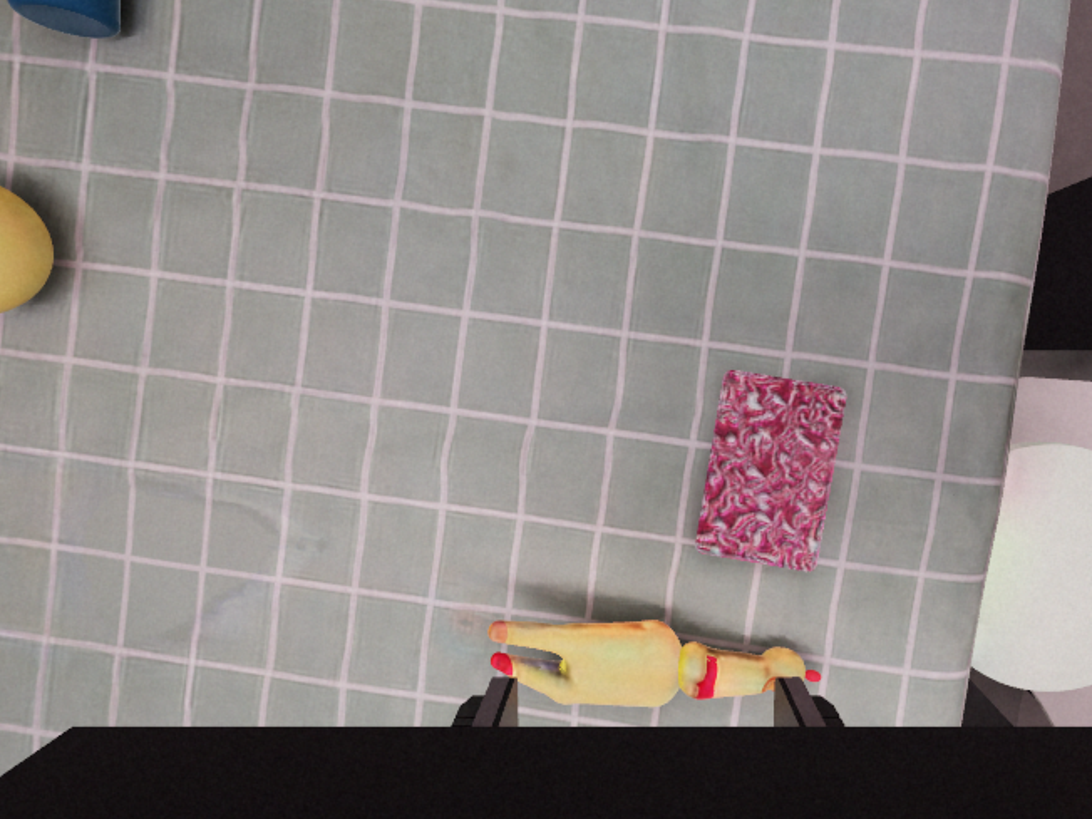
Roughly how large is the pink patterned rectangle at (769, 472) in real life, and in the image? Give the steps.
Real size ≈ 8.6 cm
Edge pixels: (754, 562), (786, 378)
Size in pixels = √((786 - 754)² + (562 - 378)²) = 187 px
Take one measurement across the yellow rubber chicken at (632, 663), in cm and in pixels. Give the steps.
Real size ≈ 14.0 cm
Edge pixels: (491, 663), (803, 663)
Size in pixels = 803 - 491 = 312 px
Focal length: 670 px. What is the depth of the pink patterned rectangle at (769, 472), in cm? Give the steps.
Depth = focal length · real size / size in pixels = 670 · 8.6 / 187 = 30.8 cm
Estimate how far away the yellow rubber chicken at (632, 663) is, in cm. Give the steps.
Depth = focal length · real size / size in pixels = 670 · 14.0 / 312 = 30.1 cm
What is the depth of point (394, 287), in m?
0.32
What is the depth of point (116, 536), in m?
0.33
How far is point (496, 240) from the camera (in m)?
0.32
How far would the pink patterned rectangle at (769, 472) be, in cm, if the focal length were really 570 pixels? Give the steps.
Depth = focal length · real size / size in pixels = 570 · 8.6 / 187 = 26.2 cm
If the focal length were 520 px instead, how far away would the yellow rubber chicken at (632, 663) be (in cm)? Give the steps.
Depth = focal length · real size / size in pixels = 520 · 14.0 / 312 = 23.3 cm
